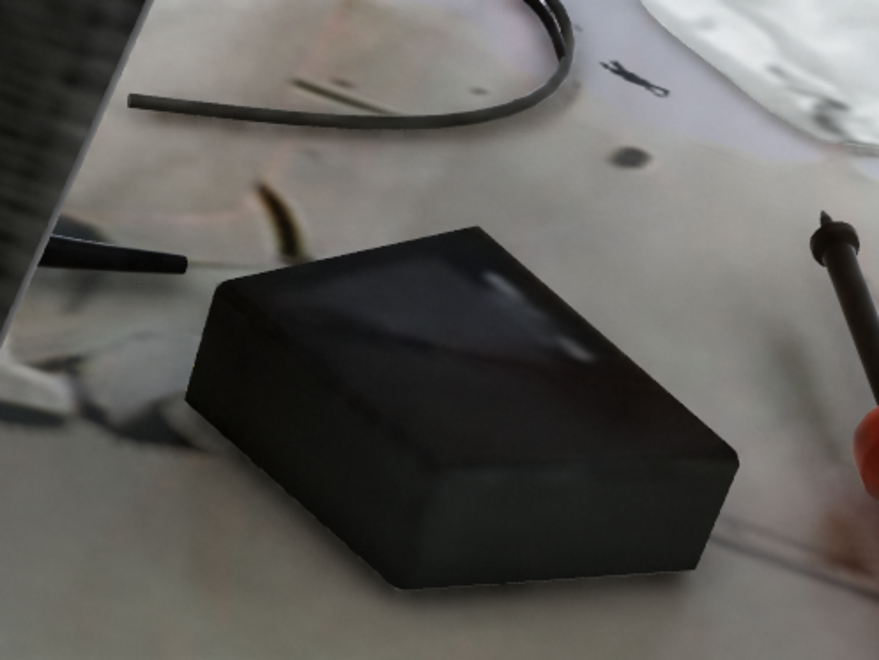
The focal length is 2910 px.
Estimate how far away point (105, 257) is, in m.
0.675
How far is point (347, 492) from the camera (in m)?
0.618
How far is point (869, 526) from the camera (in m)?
0.691
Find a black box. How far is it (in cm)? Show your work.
Pixel: (561, 480)
Edge pixels: (278, 268), (628, 574)
Size in pixels = sqrt((628 - 278)**2 + (574 - 268)**2) = 465 px
Actual size ~ 10.2 cm
Depth = focal length * actual size / size in pixels = 2910 * 10.2 / 465 = 63.8 cm
